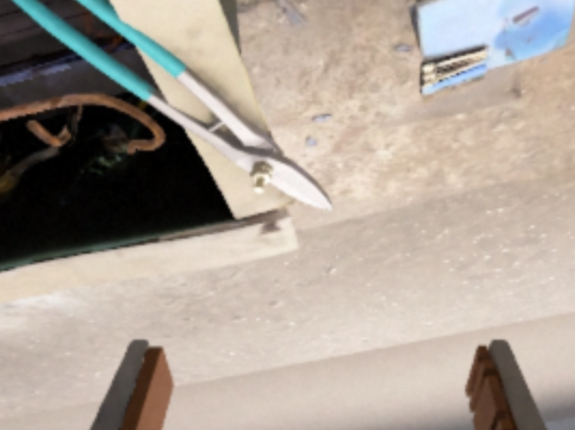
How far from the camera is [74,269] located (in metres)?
0.435

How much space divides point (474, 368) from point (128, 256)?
0.353 metres

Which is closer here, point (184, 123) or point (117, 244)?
point (184, 123)

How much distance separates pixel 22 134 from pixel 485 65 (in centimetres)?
75.3

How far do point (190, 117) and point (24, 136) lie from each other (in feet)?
0.946

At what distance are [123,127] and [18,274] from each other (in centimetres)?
15.7

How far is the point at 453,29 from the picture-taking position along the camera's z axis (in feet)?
2.826

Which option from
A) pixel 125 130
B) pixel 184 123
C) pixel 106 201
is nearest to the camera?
pixel 184 123

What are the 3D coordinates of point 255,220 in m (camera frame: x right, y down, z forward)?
(-0.025, 0.005, 0.419)

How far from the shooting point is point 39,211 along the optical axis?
472 millimetres

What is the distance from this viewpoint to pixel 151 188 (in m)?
0.452

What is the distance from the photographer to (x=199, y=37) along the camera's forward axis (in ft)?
0.901

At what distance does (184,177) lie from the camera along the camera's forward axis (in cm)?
44.9

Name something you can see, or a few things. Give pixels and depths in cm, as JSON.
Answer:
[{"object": "blue topped stool", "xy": [455, 29], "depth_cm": 86.2}, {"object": "teal handled metal snips", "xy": [259, 164], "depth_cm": 33.1}]

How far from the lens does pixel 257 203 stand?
38.6 cm

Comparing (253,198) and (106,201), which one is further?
(106,201)

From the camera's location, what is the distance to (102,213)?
0.452 meters

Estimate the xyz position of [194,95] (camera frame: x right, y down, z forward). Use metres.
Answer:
(-0.051, -0.066, 0.298)
